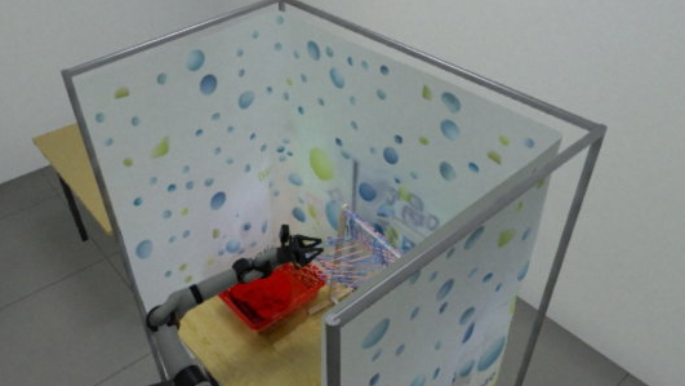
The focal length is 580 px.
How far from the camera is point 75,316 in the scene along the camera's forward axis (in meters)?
3.088

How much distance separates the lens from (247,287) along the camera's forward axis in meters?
2.064

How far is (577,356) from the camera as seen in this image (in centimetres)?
291.7

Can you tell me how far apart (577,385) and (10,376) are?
8.935 ft

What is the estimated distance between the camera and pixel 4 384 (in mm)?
2762

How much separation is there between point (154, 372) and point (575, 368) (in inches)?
80.60

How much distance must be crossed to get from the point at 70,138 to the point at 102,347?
1123mm

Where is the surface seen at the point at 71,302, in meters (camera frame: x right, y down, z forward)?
(-1.492, 0.604, 3.165)

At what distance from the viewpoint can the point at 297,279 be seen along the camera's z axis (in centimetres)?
229.8

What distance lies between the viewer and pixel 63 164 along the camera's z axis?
2.919 meters

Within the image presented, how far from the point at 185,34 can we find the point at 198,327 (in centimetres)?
104.5

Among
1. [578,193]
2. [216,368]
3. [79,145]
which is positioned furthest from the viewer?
[79,145]

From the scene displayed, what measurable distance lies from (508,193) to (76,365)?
2.538 meters

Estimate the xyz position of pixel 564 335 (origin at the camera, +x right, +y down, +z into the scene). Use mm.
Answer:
(1130, 724, 3021)

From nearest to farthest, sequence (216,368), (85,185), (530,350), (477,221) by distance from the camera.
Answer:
(477,221), (530,350), (216,368), (85,185)

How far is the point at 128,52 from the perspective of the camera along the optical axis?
5.227 ft

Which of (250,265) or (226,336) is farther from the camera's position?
(226,336)

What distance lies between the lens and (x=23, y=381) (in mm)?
2774

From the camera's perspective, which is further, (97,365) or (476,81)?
(97,365)

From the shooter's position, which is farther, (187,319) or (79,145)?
(79,145)

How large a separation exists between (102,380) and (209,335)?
1049 millimetres

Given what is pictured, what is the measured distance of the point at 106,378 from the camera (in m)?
2.790

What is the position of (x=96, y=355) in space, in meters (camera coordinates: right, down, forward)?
(-1.240, 0.818, 2.895)
